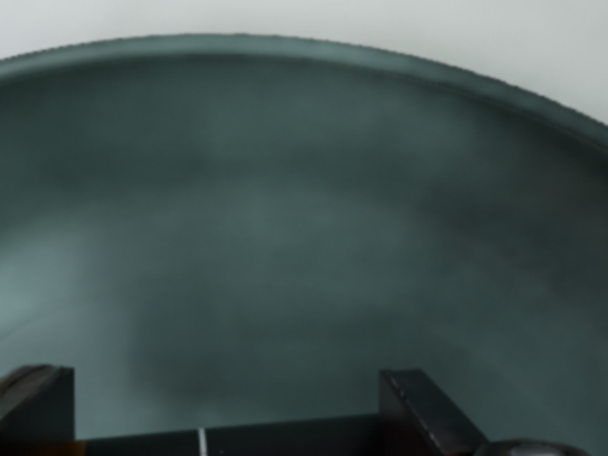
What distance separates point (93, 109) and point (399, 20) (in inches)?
2.52

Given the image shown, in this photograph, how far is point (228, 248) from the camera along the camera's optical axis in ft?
0.439

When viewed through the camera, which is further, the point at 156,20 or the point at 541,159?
the point at 156,20

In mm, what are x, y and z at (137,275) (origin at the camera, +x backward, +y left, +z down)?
(-133, 31, 9)

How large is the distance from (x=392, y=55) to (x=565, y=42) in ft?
0.204

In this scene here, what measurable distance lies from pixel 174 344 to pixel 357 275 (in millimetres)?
37

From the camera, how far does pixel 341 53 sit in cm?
9.8

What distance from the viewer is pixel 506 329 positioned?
5.44 inches

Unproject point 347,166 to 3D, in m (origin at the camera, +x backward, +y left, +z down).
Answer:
(-0.126, -0.008, -0.011)

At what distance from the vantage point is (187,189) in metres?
0.131

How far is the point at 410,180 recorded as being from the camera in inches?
4.97

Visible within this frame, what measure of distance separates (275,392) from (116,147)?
54 millimetres

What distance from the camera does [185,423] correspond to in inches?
5.32

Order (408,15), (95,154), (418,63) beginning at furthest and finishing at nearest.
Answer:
(408,15)
(95,154)
(418,63)

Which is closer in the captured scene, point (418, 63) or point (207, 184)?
point (418, 63)

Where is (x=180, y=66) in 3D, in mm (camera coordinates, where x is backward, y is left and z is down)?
(-105, 18, -24)

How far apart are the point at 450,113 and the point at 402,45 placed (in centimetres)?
3.7

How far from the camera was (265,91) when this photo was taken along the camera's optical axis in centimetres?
11.1

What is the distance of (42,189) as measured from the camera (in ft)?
0.408

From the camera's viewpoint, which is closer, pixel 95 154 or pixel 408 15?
pixel 95 154

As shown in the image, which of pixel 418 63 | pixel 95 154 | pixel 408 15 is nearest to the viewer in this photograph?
pixel 418 63

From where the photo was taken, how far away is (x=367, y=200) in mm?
132
